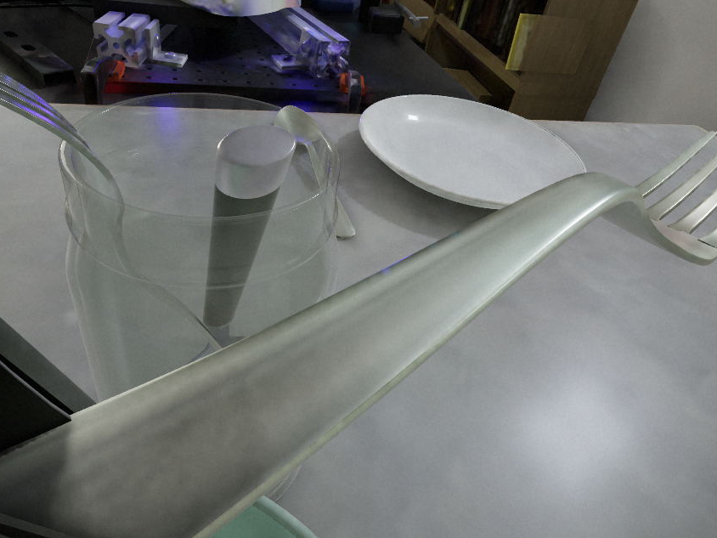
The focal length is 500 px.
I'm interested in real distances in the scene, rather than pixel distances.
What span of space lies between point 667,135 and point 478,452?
1.769 ft

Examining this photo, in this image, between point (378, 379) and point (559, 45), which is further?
point (559, 45)

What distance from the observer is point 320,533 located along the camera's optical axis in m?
0.193

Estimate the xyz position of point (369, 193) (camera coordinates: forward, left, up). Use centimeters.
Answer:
(38.4, -0.8, 5.9)

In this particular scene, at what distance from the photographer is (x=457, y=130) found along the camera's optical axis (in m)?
0.485

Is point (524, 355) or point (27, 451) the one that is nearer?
point (27, 451)

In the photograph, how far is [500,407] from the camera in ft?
0.821

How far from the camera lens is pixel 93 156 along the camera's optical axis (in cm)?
9.5

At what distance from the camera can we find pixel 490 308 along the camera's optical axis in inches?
12.00

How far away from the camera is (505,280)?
0.051 meters

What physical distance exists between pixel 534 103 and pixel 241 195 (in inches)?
75.94

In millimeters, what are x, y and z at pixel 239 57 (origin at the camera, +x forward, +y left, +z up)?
(589, 142, 253)

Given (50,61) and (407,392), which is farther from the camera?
(50,61)

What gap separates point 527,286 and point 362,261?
110mm

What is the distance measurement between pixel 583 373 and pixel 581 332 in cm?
3.3

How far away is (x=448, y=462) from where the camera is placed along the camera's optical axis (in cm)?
22.3

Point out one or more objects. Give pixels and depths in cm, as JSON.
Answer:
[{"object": "utensil", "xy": [357, 347], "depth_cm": 4.5}, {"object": "silver fork", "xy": [5, 87], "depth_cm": 8.7}, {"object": "white plate", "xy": [420, 131], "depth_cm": 47.1}]

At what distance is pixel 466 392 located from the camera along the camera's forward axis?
0.254 meters
